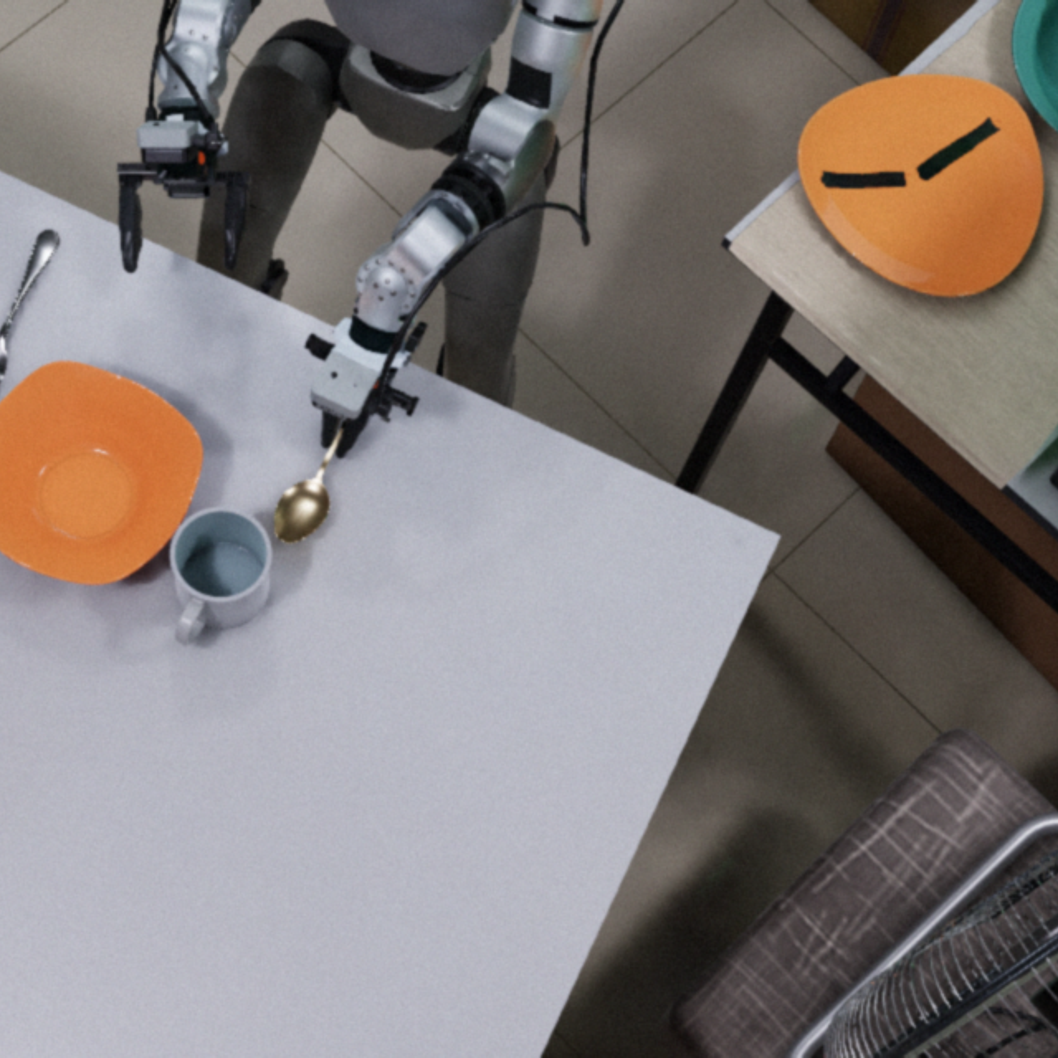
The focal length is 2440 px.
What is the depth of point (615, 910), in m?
2.85
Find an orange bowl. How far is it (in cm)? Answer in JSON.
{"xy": [98, 453], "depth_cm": 218.9}
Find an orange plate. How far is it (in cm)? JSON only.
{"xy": [881, 164], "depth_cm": 236.5}
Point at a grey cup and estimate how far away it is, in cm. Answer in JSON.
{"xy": [222, 571], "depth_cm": 216.2}
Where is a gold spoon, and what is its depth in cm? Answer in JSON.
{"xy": [291, 516], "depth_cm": 217.3}
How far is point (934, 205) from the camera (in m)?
2.35
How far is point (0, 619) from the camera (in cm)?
213.3
